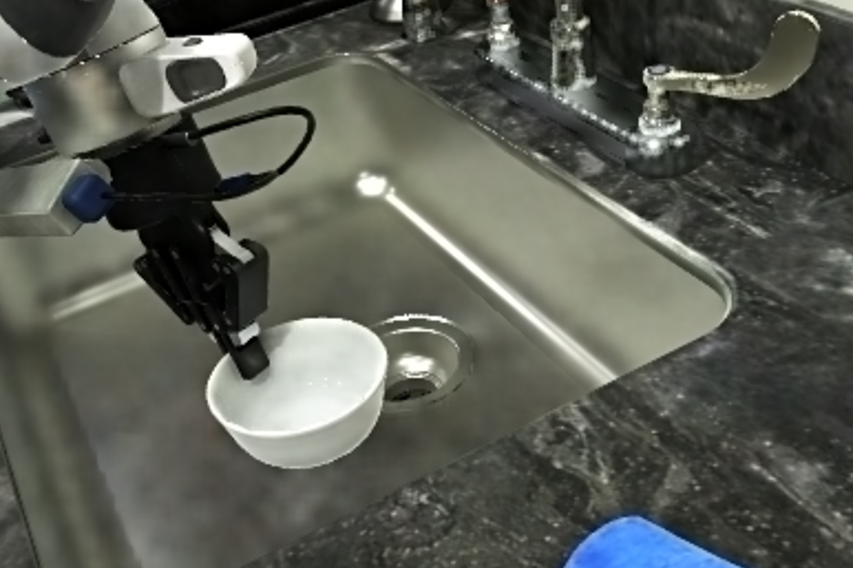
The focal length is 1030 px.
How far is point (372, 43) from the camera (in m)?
0.947
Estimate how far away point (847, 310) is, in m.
0.546
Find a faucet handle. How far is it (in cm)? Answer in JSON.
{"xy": [792, 36], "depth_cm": 59.4}
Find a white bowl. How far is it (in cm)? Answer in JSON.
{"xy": [295, 398], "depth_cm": 71.1}
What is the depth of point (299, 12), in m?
1.006
